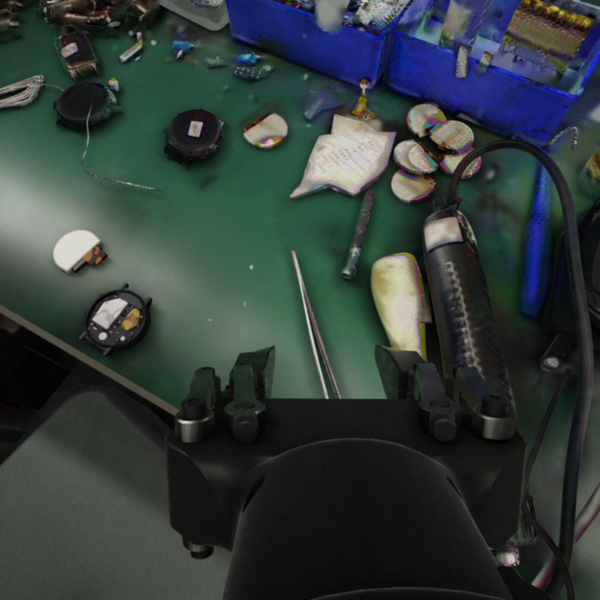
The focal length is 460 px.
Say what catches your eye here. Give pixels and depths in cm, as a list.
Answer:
- black round housing (198, 143): 35.5 cm
- black electric screwdriver (453, 264): 28.3 cm
- white paper sheet (363, 154): 35.8 cm

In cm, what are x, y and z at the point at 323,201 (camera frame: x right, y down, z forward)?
(1.8, -7.5, 34.6)

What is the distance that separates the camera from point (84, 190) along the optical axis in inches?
13.93

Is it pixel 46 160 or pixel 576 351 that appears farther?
pixel 46 160

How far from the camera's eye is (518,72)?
377mm

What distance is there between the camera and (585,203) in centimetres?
34.1

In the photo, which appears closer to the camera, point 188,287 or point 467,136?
point 188,287

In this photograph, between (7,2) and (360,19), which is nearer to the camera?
(360,19)

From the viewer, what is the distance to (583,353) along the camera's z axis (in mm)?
224

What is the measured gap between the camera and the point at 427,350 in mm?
299

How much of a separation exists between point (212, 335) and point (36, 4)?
0.39m

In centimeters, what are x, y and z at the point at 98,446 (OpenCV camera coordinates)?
(-32.6, 23.7, 73.7)

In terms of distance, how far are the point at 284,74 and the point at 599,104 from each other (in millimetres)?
265

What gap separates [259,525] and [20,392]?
41.21 inches

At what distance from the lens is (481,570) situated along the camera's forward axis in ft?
0.21

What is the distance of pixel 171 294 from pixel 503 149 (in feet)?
0.92

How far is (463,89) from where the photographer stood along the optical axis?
351mm

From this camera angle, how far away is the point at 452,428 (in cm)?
11.2
